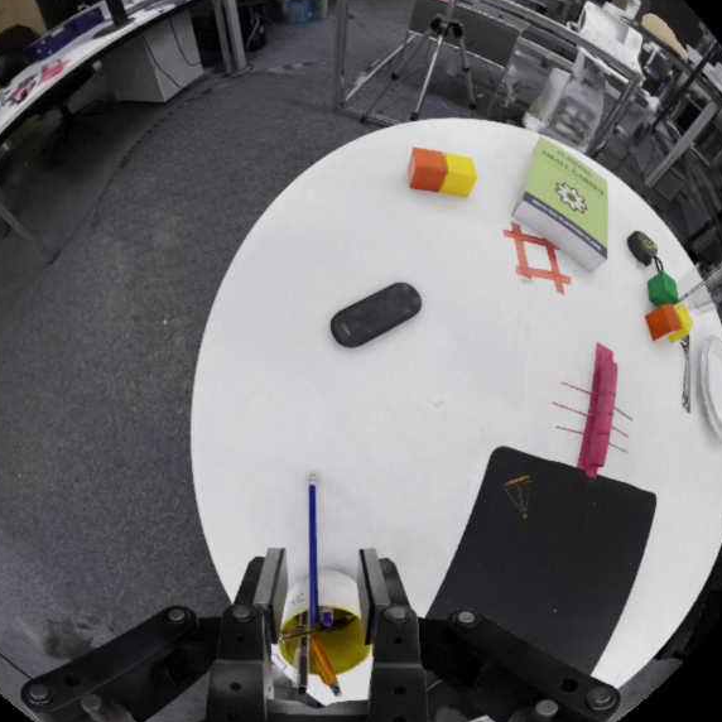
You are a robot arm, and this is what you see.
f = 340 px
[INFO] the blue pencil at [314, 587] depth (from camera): 23.5 cm
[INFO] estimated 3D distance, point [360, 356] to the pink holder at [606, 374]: 36.3 cm
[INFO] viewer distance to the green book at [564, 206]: 45.9 cm
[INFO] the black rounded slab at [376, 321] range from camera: 39.7 cm
